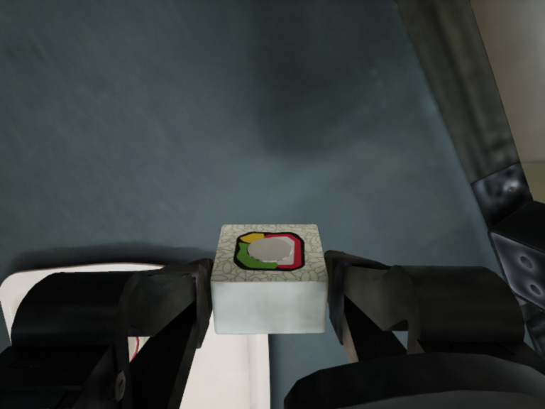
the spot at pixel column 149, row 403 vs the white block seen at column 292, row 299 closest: spot at pixel column 149, row 403
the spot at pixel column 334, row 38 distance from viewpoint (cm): 18.4
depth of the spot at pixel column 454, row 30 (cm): 18.2
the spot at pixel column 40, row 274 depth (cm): 22.2
